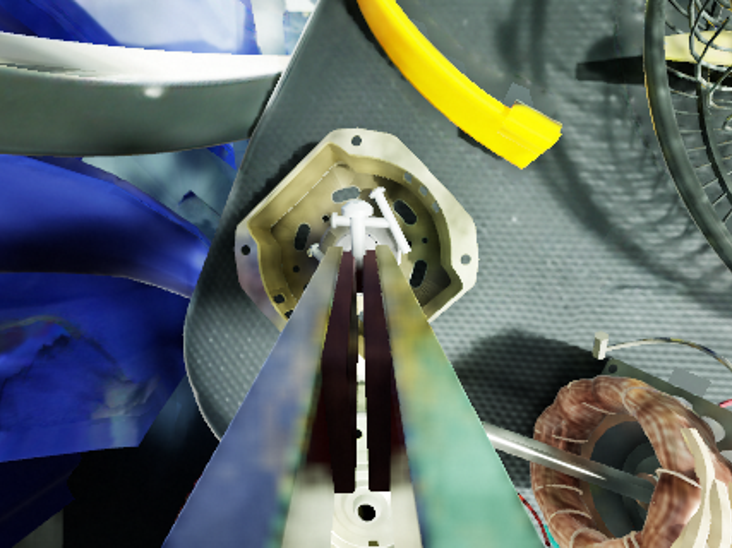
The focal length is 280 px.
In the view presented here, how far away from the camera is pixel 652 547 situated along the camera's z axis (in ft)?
0.27

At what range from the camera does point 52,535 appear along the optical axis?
0.88 meters

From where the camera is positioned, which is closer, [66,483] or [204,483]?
[204,483]

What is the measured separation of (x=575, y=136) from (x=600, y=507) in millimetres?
169

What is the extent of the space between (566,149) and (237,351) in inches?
8.04

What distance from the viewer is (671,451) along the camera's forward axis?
87mm

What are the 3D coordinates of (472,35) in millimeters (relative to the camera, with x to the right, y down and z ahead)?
(52, -119, 143)

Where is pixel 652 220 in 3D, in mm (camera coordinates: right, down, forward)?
(140, -26, 141)

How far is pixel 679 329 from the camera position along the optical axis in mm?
143

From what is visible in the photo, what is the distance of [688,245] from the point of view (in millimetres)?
141

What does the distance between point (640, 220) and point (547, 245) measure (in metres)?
0.04

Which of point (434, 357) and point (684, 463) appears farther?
point (684, 463)

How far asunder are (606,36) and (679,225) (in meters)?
0.10

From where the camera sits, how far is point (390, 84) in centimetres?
14.7

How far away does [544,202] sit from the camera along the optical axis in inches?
5.70

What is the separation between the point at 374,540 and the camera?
13.4 cm

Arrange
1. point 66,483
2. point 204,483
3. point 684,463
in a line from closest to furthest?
point 204,483 → point 684,463 → point 66,483
